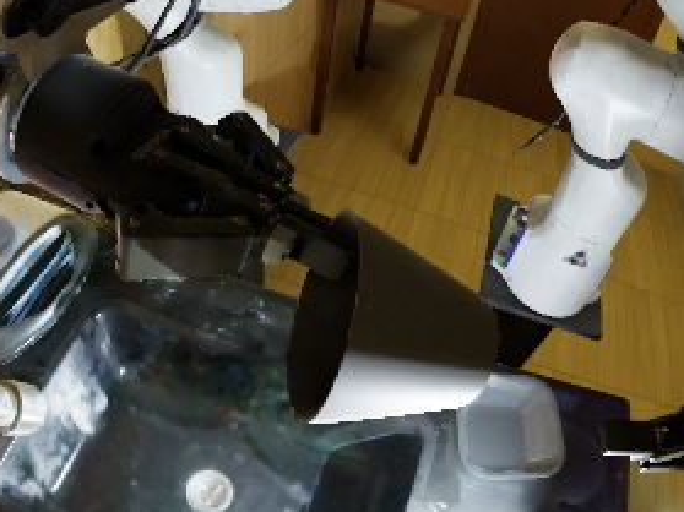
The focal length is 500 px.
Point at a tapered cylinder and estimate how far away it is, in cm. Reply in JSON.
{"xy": [418, 317], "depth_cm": 18.5}
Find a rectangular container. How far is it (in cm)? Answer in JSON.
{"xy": [523, 417], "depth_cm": 56.8}
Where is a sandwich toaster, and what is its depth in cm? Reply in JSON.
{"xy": [40, 258], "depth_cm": 55.2}
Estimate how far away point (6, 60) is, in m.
0.194
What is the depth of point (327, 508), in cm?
57.6
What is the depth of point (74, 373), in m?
0.569
